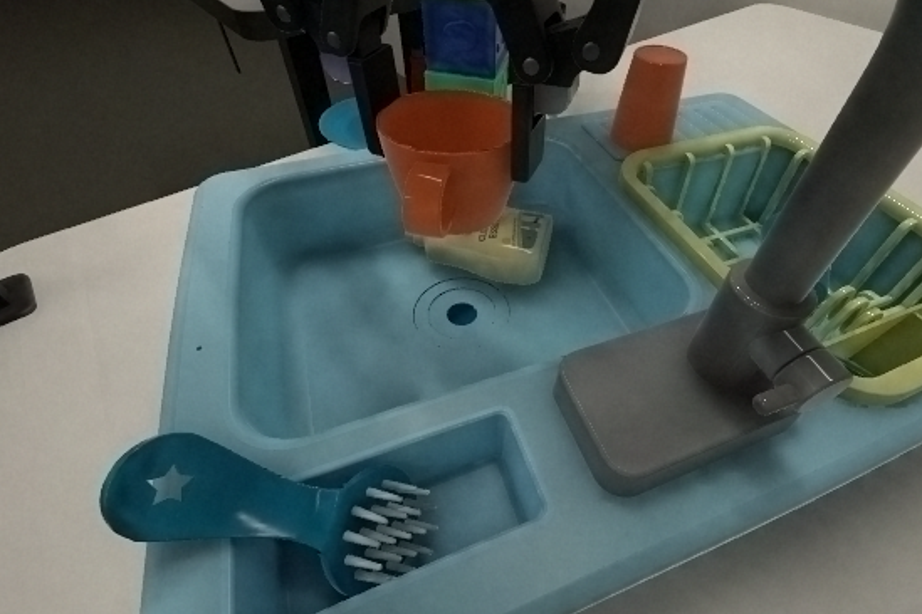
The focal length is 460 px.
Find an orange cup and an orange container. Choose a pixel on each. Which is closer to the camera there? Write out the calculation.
Orange cup: pixel (630, 126), depth ~ 28.3 cm
Orange container: pixel (450, 131), depth ~ 20.8 cm
Comparison: 20.8 < 28.3
Closer to the camera: orange container
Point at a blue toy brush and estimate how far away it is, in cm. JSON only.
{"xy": [353, 546], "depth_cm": 14.5}
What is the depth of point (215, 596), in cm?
12.7
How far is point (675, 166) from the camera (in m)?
0.290
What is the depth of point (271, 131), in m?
1.765
